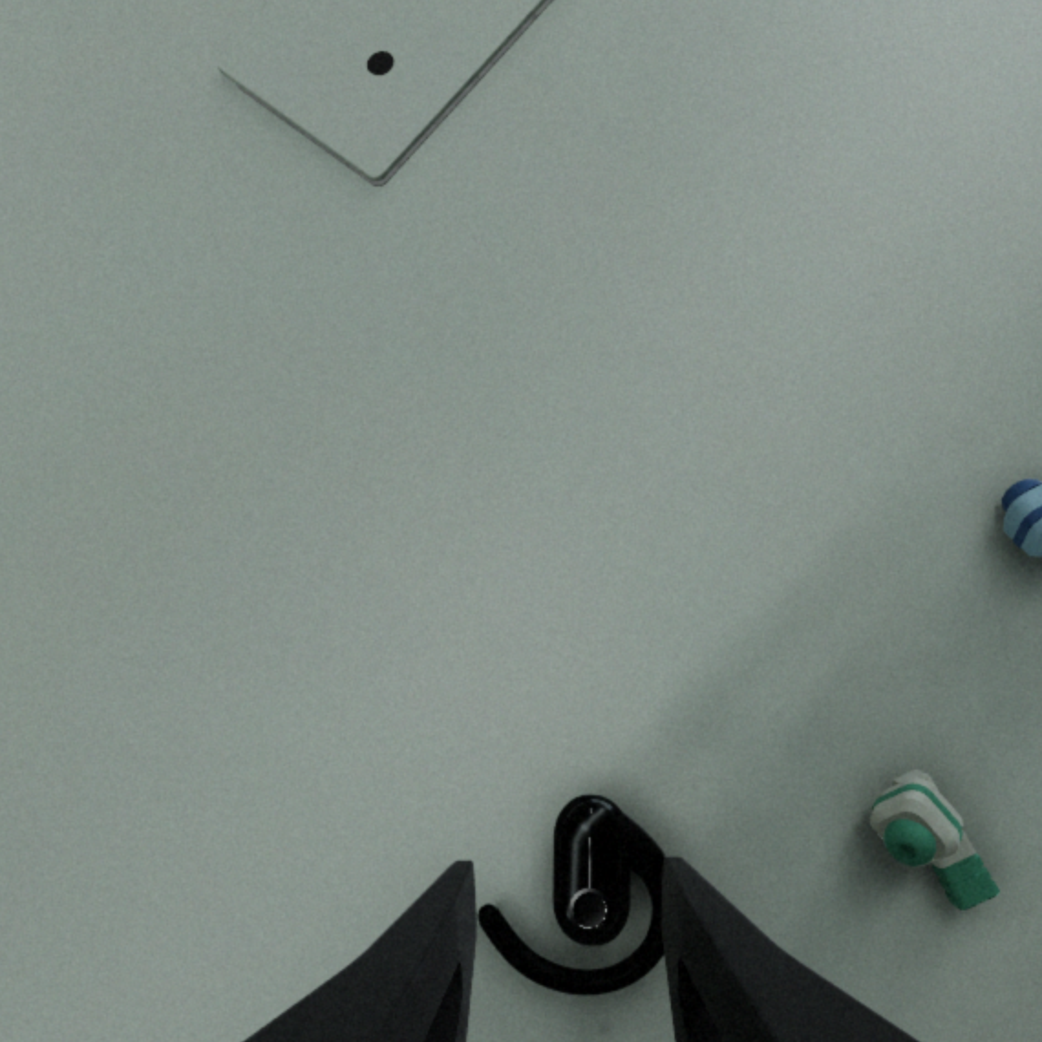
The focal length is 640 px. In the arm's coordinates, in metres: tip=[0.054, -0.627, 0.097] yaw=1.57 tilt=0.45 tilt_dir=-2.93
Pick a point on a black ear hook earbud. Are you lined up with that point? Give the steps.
Black ear hook earbud: pixel (596, 887)
Going straight down, the gripper lands at: (582, 844)
Offset right in the image ≈ 0.003 m
Offset up in the image ≈ -0.009 m
Image right, in the arm's axes = (cos(yaw), sin(yaw)) = (cos(1.57), sin(1.57)) = (0.001, 1.000)
Image up, in the arm's axes = (-sin(yaw), cos(yaw)) = (-1.000, 0.001)
Move = offset right * image right + offset up * image up = 0.003 * (0.001, 1.000) + (-0.009) * (-1.000, 0.001) = (0.009, 0.003) m
Target = tip + move = (0.054, -0.627) + (0.009, 0.003) = (0.063, -0.624) m
Length of the move = sqrt(0.009^2 + 0.003^2) = 0.009 m
Lined up (within 0.02 m)? 0.009 < 0.02, so yes
